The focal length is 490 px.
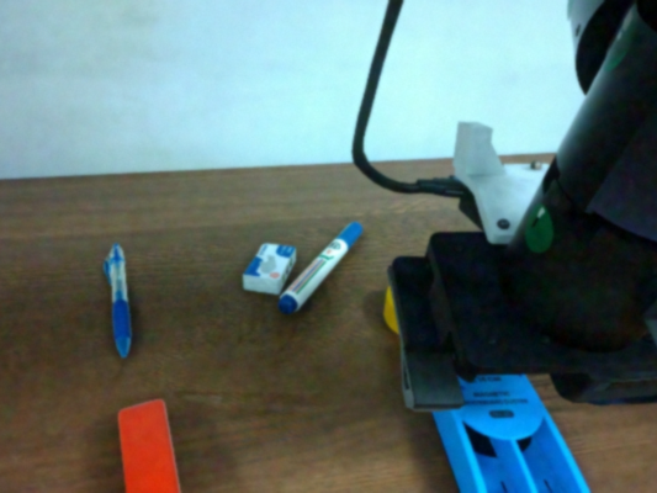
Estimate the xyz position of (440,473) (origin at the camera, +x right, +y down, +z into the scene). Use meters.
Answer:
(0.059, 0.120, 0.261)

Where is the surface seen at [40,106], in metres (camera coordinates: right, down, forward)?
(-0.314, -0.152, 0.517)

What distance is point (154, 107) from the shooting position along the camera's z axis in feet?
1.794

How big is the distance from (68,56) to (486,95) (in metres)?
0.493

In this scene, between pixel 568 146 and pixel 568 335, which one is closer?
pixel 568 146

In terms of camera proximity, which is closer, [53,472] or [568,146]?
[568,146]

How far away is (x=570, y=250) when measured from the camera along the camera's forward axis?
6.26 inches

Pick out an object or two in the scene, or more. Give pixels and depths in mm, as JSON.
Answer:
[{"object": "blue pen", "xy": [118, 259], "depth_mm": 397}, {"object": "red rectangular block", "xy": [141, 441], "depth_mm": 226}]

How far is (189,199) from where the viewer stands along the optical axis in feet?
1.721

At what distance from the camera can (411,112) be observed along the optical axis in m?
0.624

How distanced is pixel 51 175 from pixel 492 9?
551mm

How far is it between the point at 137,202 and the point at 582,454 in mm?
445

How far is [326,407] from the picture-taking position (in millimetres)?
293

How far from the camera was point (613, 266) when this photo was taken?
15.1cm

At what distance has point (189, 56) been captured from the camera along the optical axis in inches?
20.79

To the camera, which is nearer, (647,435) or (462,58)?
(647,435)

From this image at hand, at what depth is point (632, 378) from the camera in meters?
0.186

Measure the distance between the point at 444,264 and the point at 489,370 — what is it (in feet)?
0.154
